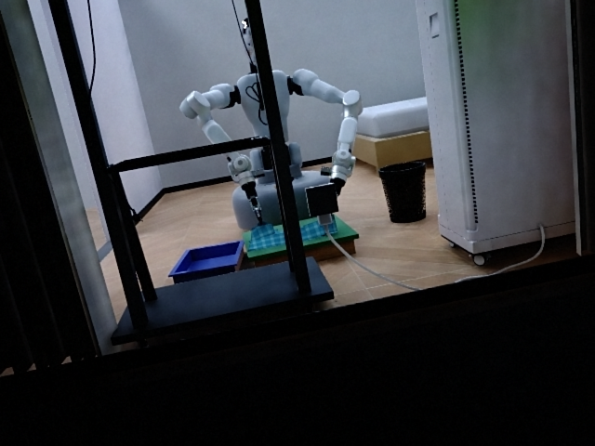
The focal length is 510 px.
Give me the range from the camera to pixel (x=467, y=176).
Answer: 1.73 metres
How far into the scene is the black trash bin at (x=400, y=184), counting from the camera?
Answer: 2.46 metres
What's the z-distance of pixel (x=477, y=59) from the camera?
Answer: 1.63 metres
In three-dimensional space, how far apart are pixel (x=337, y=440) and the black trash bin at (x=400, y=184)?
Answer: 1.61 metres
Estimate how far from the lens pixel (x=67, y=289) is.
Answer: 1.48 metres
